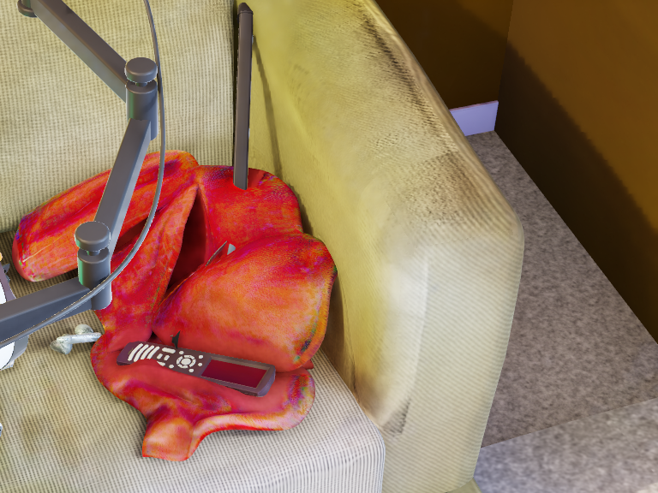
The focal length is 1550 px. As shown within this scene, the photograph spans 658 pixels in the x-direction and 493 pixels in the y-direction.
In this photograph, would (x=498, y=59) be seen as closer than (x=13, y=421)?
No

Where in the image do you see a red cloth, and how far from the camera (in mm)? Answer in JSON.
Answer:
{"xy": [270, 321], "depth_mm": 2161}

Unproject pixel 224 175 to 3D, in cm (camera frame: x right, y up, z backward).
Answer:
(-15.6, 10.6, -229.7)

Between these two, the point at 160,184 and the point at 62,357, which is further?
the point at 62,357

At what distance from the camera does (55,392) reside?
2185mm

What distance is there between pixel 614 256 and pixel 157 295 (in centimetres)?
109.8

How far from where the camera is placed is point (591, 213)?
3.048 metres

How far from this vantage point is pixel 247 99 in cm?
232.9

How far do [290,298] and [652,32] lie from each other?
0.932m

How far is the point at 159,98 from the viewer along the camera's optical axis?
4.425ft

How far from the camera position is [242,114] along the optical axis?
91.43 inches

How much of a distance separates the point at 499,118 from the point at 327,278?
1.271 m

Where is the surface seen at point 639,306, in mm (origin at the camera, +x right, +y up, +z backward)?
(592, -115, -2944)

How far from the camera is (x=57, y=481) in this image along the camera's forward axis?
2049 mm

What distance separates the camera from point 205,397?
82.83 inches

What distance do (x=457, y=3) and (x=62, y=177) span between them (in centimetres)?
105.8

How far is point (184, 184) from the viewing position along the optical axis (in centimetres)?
229.4

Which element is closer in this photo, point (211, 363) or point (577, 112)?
point (211, 363)

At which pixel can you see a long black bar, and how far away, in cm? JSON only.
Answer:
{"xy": [243, 39], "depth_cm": 235.6}

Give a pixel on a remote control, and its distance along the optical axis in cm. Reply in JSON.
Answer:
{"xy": [194, 365], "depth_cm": 216.2}
